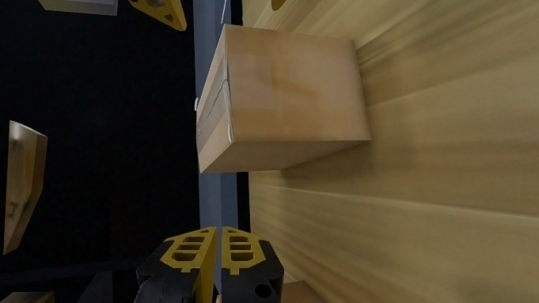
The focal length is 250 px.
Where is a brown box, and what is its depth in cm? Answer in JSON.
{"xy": [302, 85], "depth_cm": 21.4}
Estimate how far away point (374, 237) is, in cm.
22.3
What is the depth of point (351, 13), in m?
0.243
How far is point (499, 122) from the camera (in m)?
0.138
